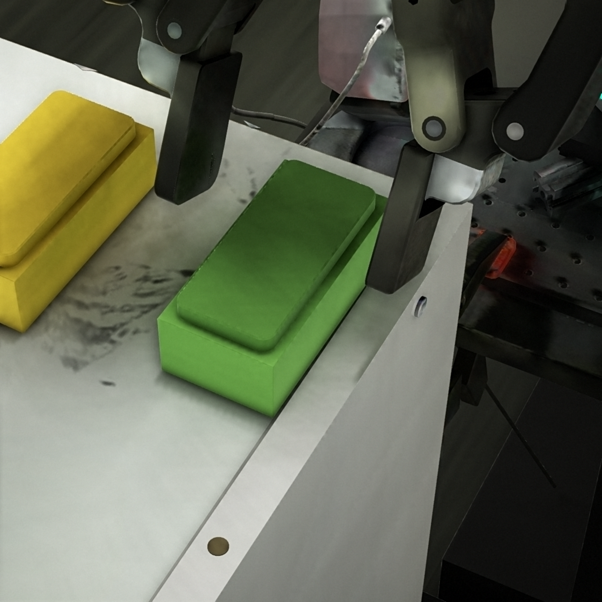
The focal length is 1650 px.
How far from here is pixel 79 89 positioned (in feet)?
1.586

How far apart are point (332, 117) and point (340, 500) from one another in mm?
810

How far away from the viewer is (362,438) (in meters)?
0.433

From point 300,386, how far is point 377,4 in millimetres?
692

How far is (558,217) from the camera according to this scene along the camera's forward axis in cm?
115.2

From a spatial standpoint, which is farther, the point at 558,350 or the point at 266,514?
the point at 558,350

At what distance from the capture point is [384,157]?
1.209m

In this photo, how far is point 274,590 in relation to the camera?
16.04 inches

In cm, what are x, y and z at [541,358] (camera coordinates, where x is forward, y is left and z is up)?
(108.4, -15.8, -3.8)

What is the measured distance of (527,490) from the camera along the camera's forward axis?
1852mm

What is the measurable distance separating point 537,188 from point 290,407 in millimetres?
785

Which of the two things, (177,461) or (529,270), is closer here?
(177,461)

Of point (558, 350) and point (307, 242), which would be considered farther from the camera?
point (558, 350)

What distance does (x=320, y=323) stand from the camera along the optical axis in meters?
0.409

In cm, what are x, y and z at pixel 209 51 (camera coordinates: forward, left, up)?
(39.8, 2.2, 6.0)

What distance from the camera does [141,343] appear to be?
41.8cm

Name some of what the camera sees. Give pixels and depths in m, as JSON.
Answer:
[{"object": "green block", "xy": [234, 343], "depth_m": 0.392}]

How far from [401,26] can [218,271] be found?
0.261 ft
